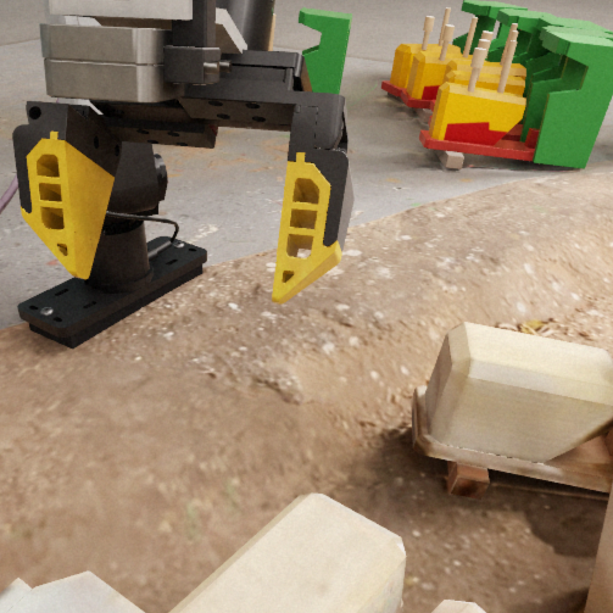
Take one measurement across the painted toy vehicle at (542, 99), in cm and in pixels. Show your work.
True size ≈ 24.2 cm
Edge pixels: (436, 99), (611, 99)
Apparent size = 611 - 436 = 175 px
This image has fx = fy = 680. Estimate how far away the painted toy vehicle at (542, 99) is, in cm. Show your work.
Distance from the camera = focal length * true size / apparent size = 680 * 24.2 / 175 = 94.0 cm
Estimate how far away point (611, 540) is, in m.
0.35
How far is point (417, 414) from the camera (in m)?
0.55
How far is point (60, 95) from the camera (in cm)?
23.5
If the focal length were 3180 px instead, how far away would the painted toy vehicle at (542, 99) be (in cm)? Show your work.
Distance from the camera = focal length * true size / apparent size = 3180 * 24.2 / 175 = 439.7 cm
